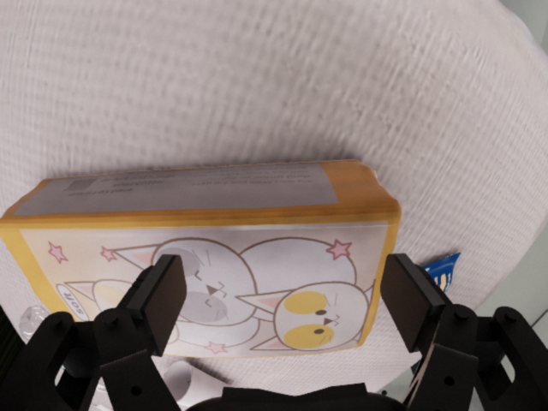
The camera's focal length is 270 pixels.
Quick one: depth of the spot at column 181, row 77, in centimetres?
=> 15.5 centimetres
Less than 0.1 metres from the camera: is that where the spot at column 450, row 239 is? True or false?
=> false
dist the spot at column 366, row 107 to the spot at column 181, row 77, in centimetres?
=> 12.4 centimetres
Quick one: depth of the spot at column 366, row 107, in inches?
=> 6.7 inches
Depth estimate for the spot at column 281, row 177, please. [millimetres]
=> 158 millimetres
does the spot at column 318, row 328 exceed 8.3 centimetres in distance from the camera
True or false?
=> true
